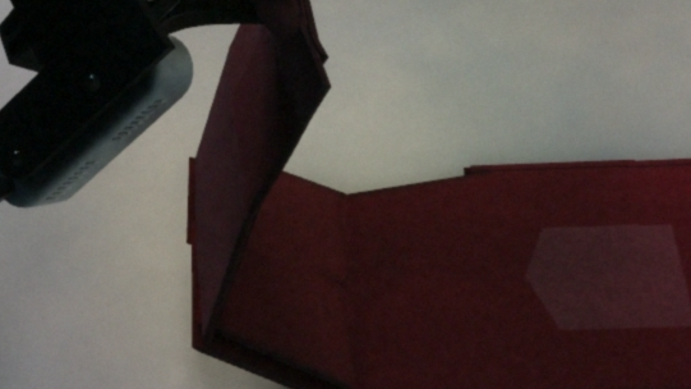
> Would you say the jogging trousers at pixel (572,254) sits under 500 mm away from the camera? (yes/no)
No
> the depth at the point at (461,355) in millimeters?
841
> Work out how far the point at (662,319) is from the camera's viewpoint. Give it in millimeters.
855
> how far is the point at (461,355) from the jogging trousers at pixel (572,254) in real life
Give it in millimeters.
87
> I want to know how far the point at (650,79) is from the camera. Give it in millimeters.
977
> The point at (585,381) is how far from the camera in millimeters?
831
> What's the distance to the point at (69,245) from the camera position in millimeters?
898
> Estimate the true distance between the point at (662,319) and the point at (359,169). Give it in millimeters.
185
